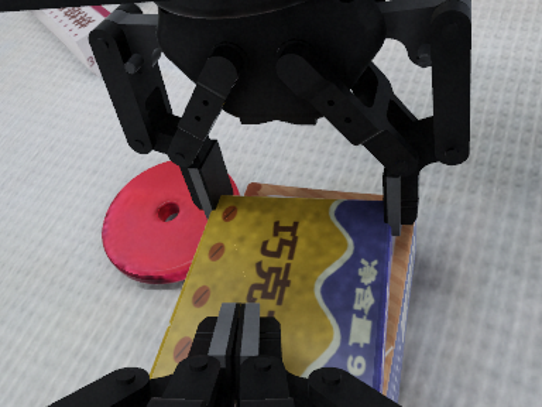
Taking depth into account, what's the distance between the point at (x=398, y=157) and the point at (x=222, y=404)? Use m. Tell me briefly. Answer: distance from the point at (x=398, y=157) to the point at (x=222, y=404) is roughly 0.11 metres
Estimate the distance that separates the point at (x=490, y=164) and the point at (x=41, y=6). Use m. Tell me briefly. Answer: Measured point to point, the point at (x=490, y=164) and the point at (x=41, y=6) are 0.27 metres apart.
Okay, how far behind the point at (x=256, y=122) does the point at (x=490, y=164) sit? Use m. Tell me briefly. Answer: In this image, the point at (x=490, y=164) is behind the point at (x=256, y=122) by roughly 0.11 metres.
